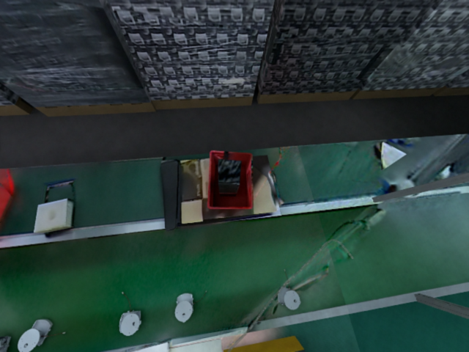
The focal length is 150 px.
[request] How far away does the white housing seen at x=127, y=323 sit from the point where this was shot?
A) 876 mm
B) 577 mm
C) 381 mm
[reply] B
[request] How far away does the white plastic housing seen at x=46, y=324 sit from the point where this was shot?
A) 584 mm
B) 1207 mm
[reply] A
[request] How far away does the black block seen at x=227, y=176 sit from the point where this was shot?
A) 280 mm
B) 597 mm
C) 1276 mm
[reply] B
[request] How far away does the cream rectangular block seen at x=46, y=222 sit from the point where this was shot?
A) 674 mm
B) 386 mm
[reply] A
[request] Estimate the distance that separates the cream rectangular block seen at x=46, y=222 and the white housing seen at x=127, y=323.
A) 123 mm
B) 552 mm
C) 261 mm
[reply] B
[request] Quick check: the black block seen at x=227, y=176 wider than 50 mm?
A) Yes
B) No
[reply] A
